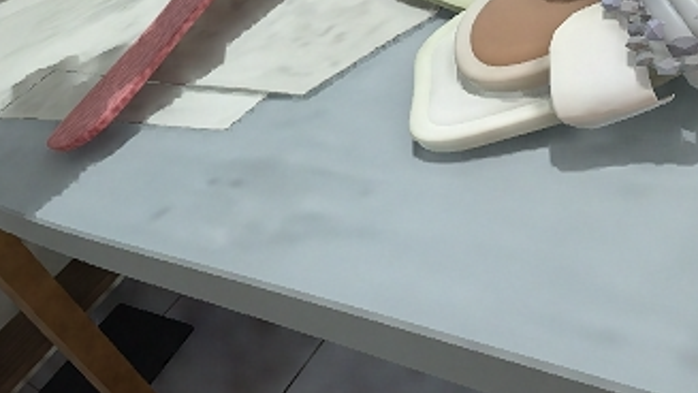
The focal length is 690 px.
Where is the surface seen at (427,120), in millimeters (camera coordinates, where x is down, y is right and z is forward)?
(-25, 26, 220)

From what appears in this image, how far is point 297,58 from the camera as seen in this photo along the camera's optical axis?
30.6 centimetres

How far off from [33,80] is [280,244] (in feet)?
0.915

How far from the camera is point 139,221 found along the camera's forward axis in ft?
0.837

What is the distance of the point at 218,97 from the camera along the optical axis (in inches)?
12.10

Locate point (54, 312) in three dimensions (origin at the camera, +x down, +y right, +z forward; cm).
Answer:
(14.5, -37.1, 89.5)

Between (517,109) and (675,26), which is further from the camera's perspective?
(517,109)

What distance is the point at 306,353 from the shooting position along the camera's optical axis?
121.8 centimetres

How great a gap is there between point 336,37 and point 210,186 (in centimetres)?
9.8

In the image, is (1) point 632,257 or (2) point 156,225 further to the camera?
(2) point 156,225

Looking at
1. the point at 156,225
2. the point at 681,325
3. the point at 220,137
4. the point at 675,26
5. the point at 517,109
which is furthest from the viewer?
the point at 220,137

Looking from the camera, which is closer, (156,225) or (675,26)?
(675,26)

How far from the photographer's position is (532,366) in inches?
5.97

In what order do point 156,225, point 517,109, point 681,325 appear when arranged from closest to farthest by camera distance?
point 681,325
point 517,109
point 156,225

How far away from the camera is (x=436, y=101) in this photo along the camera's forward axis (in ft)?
0.729

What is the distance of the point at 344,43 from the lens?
0.300 m

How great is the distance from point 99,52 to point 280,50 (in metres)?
0.152

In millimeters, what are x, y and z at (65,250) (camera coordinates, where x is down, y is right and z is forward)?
(22, -117, 292)

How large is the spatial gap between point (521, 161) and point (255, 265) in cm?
8.6

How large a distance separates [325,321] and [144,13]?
31.5cm

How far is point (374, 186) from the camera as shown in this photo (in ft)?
0.717

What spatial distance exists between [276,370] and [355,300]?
1.072m

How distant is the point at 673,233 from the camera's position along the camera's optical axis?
16.2 cm
